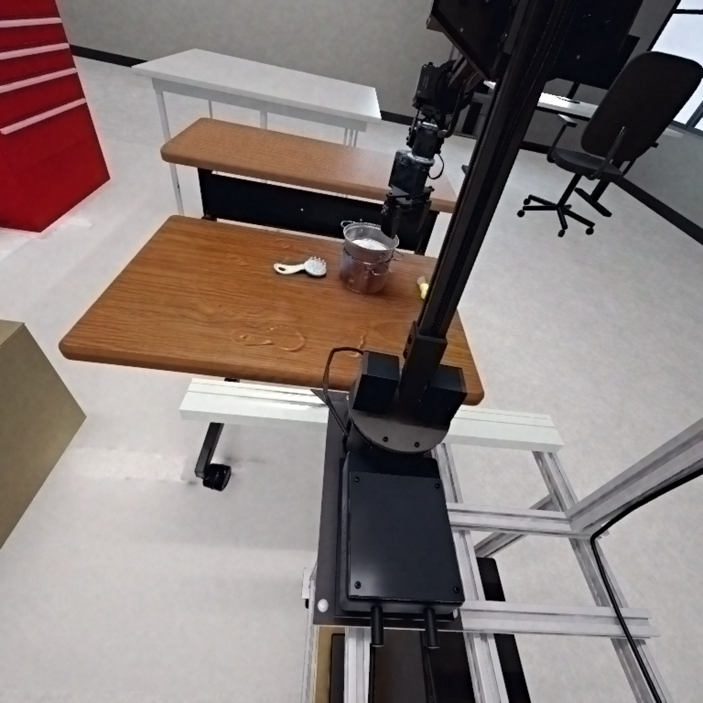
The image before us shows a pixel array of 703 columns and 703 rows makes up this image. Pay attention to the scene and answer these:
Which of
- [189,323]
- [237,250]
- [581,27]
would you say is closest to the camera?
[581,27]

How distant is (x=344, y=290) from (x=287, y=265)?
12.3 centimetres

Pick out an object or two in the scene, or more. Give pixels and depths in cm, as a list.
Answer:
- shallow pot [373, 243]: 65.6 cm

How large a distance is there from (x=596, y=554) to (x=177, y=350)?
549 millimetres

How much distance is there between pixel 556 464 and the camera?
1.471 ft

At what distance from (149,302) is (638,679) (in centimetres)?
71.6

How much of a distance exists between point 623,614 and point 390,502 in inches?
9.58

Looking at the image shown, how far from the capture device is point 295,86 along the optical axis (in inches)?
57.07

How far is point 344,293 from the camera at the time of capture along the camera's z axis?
0.642 meters

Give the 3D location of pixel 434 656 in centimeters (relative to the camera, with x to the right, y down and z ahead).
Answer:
(10.1, 37.4, 41.9)

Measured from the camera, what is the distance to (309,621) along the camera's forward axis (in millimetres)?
669

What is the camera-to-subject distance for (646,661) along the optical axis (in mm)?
310

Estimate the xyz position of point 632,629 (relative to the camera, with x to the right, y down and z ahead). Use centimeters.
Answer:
(25.1, 24.8, 30.5)

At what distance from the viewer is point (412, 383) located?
11.17 inches

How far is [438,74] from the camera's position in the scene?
1.165ft

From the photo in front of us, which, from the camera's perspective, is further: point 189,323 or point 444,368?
point 189,323

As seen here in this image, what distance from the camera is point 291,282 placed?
2.090 ft

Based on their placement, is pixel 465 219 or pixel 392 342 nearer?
pixel 465 219
